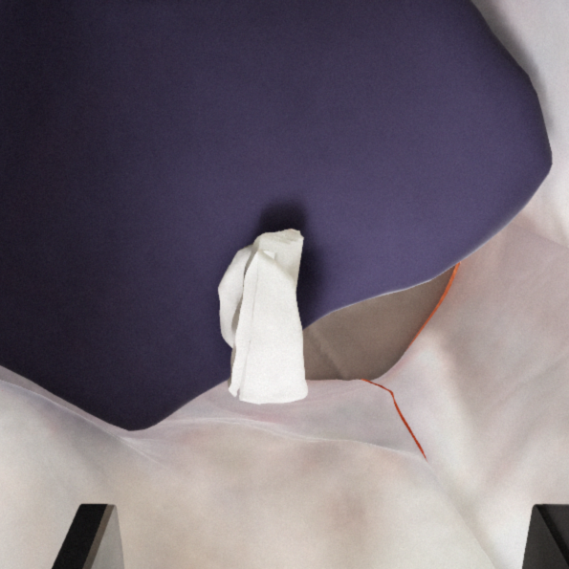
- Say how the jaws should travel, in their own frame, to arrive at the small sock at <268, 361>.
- Left by 1.6 cm, down by 4.7 cm, forward by 15.9 cm
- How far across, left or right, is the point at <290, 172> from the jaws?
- Left by 0.6 cm
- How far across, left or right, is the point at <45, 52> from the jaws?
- Left by 10.6 cm
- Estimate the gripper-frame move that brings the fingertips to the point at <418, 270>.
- Right by 6.3 cm, down by 2.2 cm, forward by 21.9 cm
